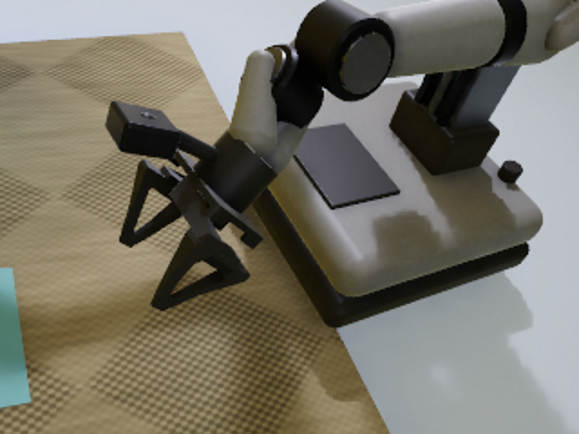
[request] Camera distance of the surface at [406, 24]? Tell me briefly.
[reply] Depth: 44.7 cm.
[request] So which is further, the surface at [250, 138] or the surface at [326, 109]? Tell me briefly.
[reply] I think the surface at [326, 109].
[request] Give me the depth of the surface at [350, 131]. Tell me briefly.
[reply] Around 105.3 cm.
